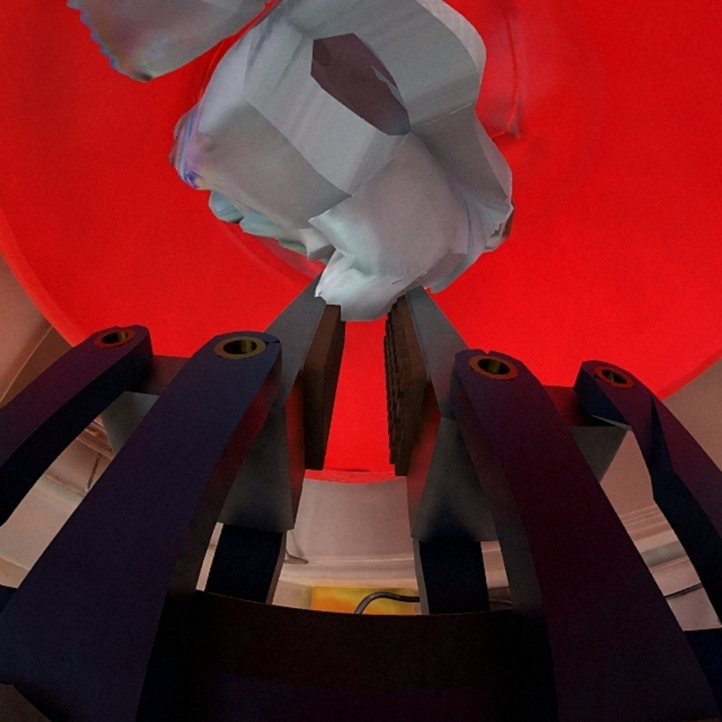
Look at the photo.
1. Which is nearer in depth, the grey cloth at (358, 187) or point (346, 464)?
It looks like the grey cloth at (358, 187) is nearer.
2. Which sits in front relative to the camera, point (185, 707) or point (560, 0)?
Point (185, 707), I think.
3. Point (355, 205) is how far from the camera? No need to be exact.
7 centimetres, roughly.
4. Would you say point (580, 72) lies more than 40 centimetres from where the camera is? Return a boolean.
false
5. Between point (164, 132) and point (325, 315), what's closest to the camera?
Point (325, 315) is nearer the lens.
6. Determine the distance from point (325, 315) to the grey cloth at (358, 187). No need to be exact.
About 3 centimetres.
